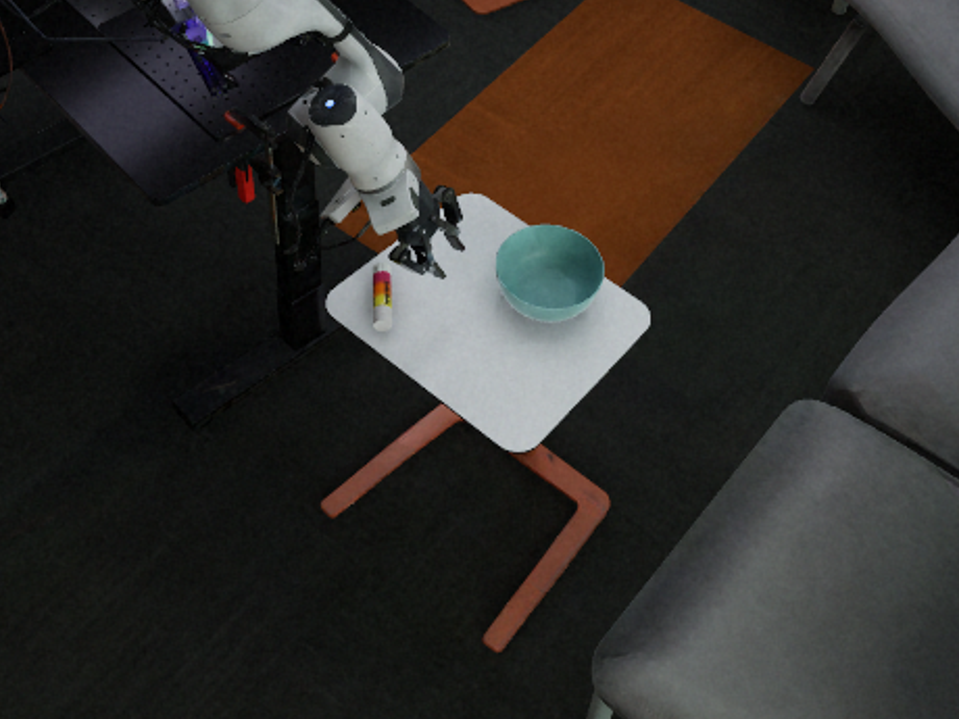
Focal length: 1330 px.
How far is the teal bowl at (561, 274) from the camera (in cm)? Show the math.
Physical size ~ 16.9 cm
Edge pixels: (496, 274), (604, 274)
Size in pixels = 604 - 496 = 108 px
Depth = focal length * physical size / size in pixels = 1330 * 16.9 / 108 = 208.1 cm
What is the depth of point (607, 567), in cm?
250.8
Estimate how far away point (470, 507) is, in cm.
257.6
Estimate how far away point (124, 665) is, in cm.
234.3
